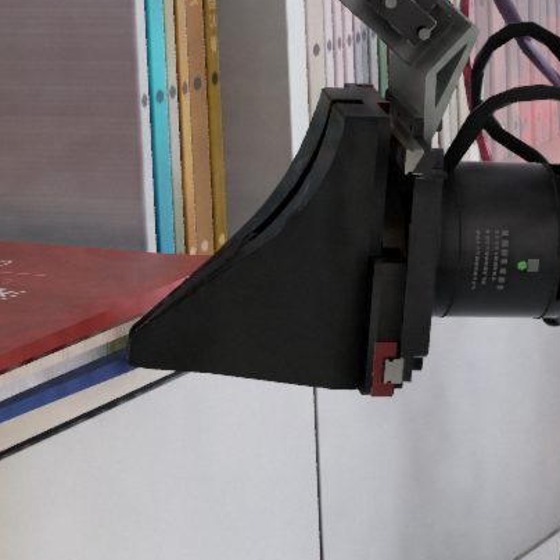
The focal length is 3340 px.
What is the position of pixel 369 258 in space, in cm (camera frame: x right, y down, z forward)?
(3.2, -0.8, 118.8)

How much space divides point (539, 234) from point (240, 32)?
252mm

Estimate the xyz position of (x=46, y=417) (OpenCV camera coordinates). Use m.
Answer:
(-0.085, 0.050, 1.219)

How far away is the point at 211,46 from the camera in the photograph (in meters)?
1.39

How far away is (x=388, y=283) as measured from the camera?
46.64 inches

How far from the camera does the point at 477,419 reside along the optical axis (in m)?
1.61

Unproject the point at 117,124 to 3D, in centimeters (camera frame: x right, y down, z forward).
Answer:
(-6.5, -6.2, 133.5)

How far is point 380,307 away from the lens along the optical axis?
1186mm

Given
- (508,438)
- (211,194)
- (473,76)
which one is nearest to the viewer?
(473,76)

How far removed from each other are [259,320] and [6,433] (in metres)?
0.10

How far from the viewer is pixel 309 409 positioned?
143.0 centimetres

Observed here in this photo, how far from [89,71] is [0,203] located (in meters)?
0.07

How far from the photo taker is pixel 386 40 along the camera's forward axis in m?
1.18

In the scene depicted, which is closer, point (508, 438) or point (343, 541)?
point (343, 541)

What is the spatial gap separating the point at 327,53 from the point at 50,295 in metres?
0.30

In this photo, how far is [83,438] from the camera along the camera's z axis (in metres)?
1.25

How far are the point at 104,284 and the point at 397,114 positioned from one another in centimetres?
13.2

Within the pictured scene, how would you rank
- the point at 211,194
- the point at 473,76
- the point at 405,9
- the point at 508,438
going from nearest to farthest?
1. the point at 405,9
2. the point at 473,76
3. the point at 211,194
4. the point at 508,438

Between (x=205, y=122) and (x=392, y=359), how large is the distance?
23.2cm

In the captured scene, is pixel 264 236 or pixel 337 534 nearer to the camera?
pixel 264 236

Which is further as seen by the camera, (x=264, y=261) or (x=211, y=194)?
(x=211, y=194)

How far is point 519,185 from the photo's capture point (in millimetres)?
1203

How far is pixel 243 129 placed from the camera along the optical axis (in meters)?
1.41
